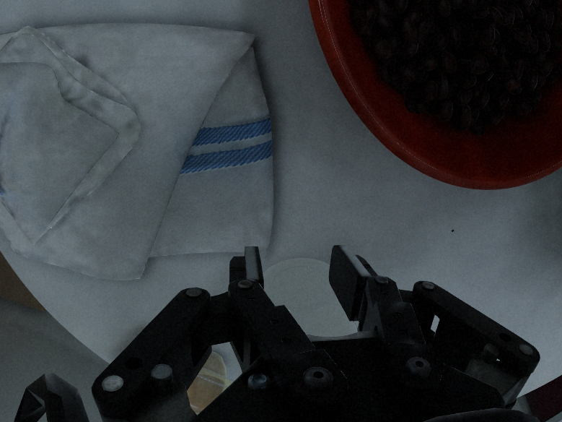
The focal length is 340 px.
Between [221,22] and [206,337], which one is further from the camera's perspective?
[221,22]

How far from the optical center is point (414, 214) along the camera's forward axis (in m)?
0.22

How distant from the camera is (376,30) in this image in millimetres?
132

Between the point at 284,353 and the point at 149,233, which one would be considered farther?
the point at 149,233

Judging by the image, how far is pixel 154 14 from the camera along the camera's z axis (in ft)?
0.46

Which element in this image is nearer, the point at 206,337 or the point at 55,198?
the point at 206,337

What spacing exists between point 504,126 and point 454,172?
5.1 centimetres

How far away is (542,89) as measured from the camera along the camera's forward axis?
139 millimetres

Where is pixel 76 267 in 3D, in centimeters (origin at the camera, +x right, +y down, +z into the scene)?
(-16.3, 4.4, 23.8)

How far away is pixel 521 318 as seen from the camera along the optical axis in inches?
11.80

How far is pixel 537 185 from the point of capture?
0.20 m

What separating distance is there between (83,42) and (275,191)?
13.8cm

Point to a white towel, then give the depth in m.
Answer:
(100, 194), 0.198 m

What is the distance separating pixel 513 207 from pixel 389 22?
0.555ft

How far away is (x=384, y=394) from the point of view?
7.4cm

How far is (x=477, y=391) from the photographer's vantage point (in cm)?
7.3

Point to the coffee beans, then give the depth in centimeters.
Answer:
(457,42), 12.7 centimeters

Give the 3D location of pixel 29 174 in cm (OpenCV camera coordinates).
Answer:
(-16.4, -2.8, 18.3)

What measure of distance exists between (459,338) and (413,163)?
68 millimetres
